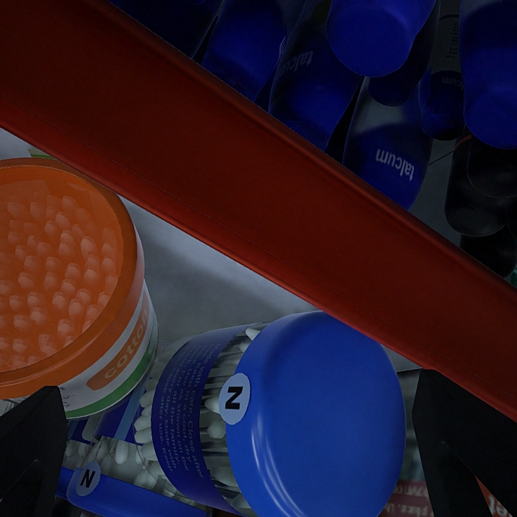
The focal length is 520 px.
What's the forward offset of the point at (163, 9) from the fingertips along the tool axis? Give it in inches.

12.7 inches ahead.

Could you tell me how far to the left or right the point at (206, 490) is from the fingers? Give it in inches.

0.5 inches to the left or so.

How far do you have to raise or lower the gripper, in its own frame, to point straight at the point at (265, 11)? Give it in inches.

Shift 2.4 inches up.

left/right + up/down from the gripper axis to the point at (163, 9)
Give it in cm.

The gripper should go 5.5 centimetres to the left and 5.8 centimetres up.

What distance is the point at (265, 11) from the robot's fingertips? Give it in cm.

approx 26.3 centimetres

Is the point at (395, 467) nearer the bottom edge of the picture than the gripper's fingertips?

Yes.

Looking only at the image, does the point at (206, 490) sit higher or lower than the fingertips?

In the image, the point at (206, 490) appears lower than the fingertips.

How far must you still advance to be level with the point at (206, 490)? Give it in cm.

Approx. 3.0 centimetres.

